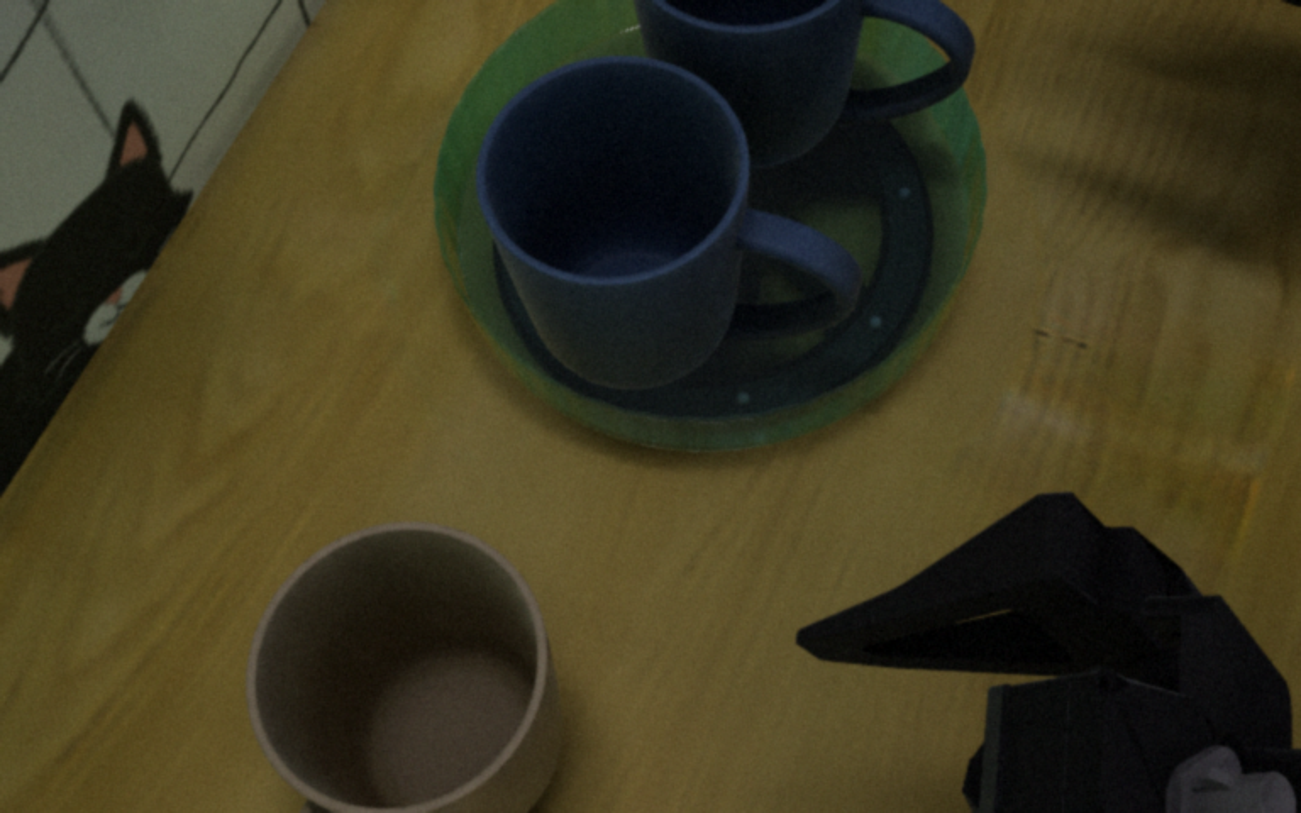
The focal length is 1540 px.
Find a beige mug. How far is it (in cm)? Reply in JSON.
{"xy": [402, 705], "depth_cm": 54.0}
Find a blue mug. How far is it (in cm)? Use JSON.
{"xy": [617, 197], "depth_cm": 57.6}
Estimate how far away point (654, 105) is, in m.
0.53
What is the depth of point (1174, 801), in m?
0.21
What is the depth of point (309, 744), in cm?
48.0
